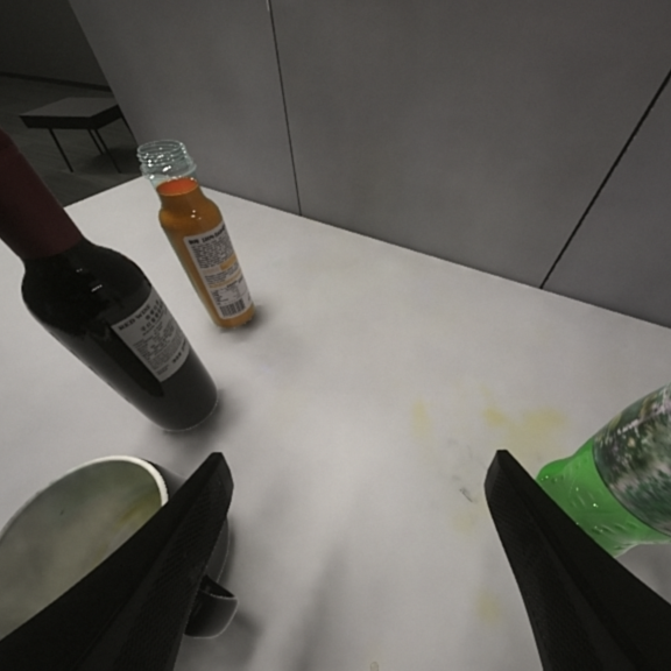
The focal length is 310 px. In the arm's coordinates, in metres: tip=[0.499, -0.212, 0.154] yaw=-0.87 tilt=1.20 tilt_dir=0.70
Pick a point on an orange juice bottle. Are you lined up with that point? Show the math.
Orange juice bottle: pixel (191, 207)
Spot straight below the gripper: (359, 532)
Error right in the image ~ -0.146 m
Error up in the image ~ 0.219 m
Image right, in the arm's axes = (cos(yaw), sin(yaw)) = (cos(-0.87), sin(-0.87)) = (0.645, -0.764)
Image up, in the arm's axes = (-sin(yaw), cos(yaw)) = (0.764, 0.645)
Move = error right * image right + error up * image up = -0.146 * (0.645, -0.764) + 0.219 * (0.764, 0.645) = (0.073, 0.253) m
New position = tip + move = (0.499, -0.212) + (0.073, 0.253) = (0.572, 0.041) m
Length of the move = sqrt(0.073**2 + 0.253**2) = 0.263 m
Lined up (within 0.02 m)? 0.263 >= 0.02, so no
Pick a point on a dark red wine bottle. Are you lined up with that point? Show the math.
Dark red wine bottle: pixel (160, 362)
Spot straight below the gripper: (359, 532)
Error right in the image ~ -0.143 m
Error up in the image ~ 0.089 m
Image right, in the arm's axes = (cos(yaw), sin(yaw)) = (cos(-0.87), sin(-0.87)) = (0.645, -0.764)
Image up, in the arm's axes = (-sin(yaw), cos(yaw)) = (0.764, 0.645)
Move = error right * image right + error up * image up = -0.143 * (0.645, -0.764) + 0.089 * (0.764, 0.645) = (-0.024, 0.167) m
New position = tip + move = (0.499, -0.212) + (-0.024, 0.167) = (0.475, -0.045) m
Length of the move = sqrt((-0.024)**2 + 0.167**2) = 0.169 m
Lined up (within 0.02 m)? 0.169 >= 0.02, so no
